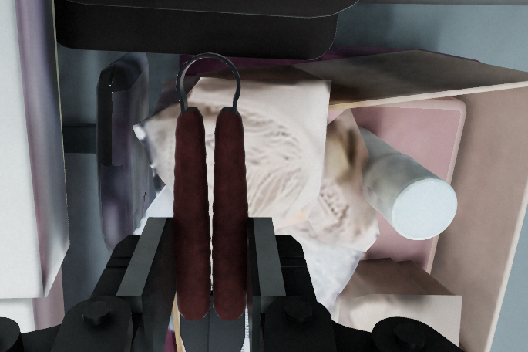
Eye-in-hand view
Should the TCP slide left or right to align with the pale blue-grey cylinder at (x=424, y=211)? Answer in JSON.
=> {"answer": "right"}
how far forward along the tool axis is the pale blue-grey cylinder relative to the finger tips
Answer in centimeters. Answer in JSON.
=> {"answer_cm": 27.1}
